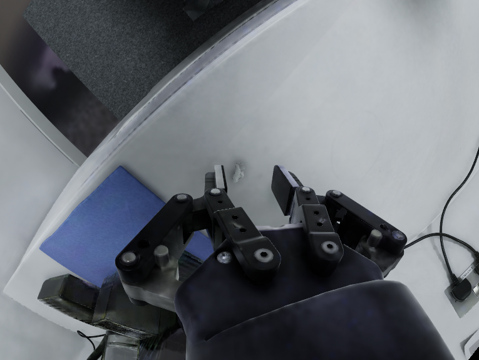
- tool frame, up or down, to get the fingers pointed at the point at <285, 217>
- down
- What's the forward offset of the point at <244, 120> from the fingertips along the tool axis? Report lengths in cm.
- 4.1 cm
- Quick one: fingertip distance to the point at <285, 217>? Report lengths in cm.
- 12.8 cm
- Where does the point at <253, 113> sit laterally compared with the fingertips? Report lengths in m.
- 0.010 m right
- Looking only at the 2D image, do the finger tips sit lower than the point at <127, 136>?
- yep
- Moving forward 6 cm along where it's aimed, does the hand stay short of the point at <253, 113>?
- nope
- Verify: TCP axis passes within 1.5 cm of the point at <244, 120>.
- nope
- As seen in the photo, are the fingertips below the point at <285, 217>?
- nope
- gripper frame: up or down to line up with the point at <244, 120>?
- up
